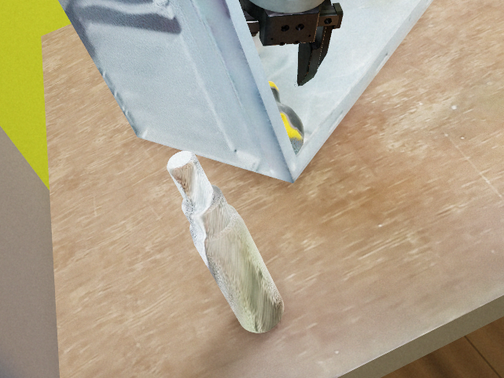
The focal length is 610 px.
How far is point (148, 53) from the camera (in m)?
0.431
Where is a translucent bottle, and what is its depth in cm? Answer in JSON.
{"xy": [220, 256], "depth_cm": 30.9}
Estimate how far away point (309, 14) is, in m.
0.396
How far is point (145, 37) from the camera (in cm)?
41.9
